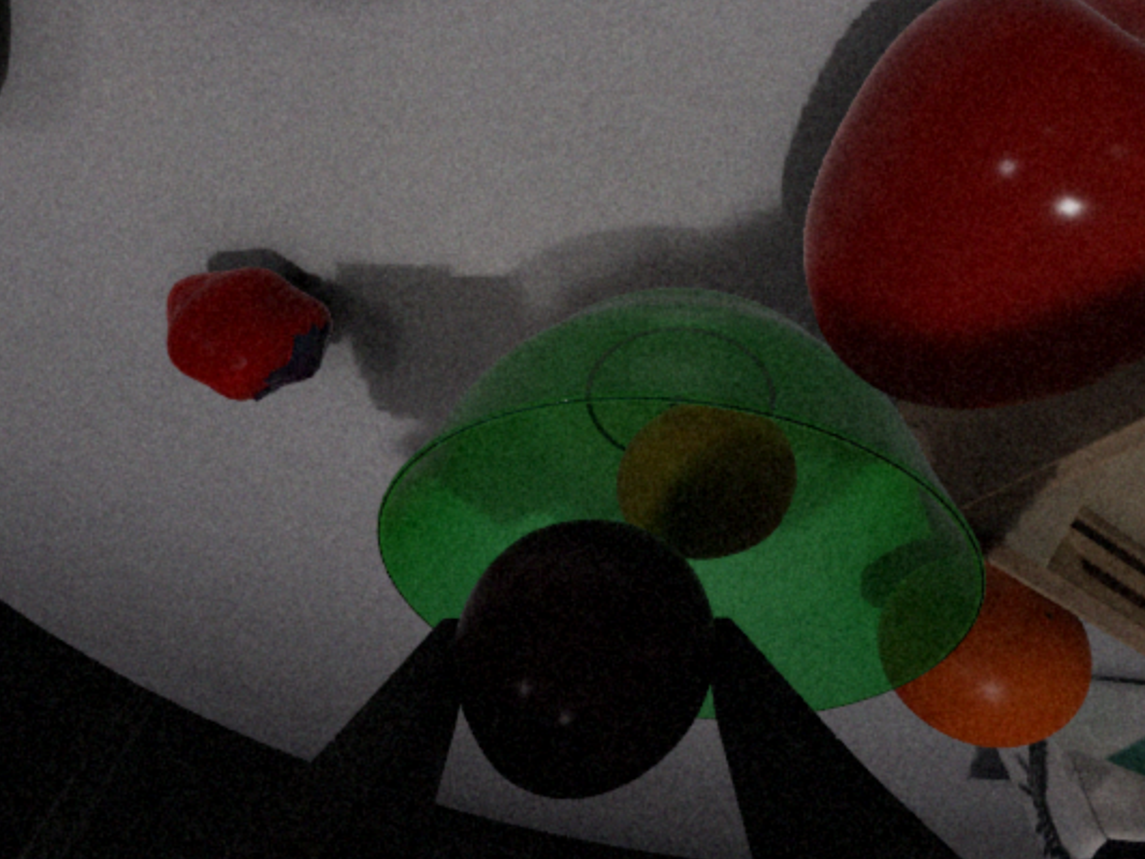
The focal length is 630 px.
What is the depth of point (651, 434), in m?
0.20
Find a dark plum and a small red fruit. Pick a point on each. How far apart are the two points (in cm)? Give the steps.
Dark plum: pixel (598, 653), depth ≈ 10.2 cm
Small red fruit: pixel (276, 321), depth ≈ 18.6 cm
Difference across the image ≈ 11.9 cm
Depth difference = 18.6 − 10.2 = 8.4 cm
Distance = √(difference across the image² + depth difference²) = √(11.9² + 8.4²) = 14.6 cm
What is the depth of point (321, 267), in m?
0.21
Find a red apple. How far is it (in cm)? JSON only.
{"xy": [969, 153], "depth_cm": 9.4}
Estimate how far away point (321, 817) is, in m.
0.08
